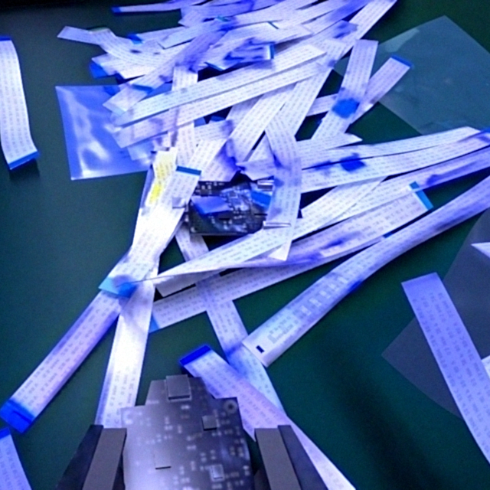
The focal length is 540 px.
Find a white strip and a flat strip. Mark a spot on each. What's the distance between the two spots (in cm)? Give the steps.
White strip: at (58, 358), depth ≈ 23.7 cm
Flat strip: at (126, 339), depth ≈ 24.5 cm
Gap across the image ≈ 3.0 cm
Depth gap = 24.5 - 23.7 = 0.8 cm
Distance = sqrt(gap across the image^2 + depth gap^2) = sqrt(3.0^2 + 0.8^2) = 3.1 cm
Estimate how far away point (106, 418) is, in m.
0.22
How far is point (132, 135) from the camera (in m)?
0.34
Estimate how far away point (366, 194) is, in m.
0.31
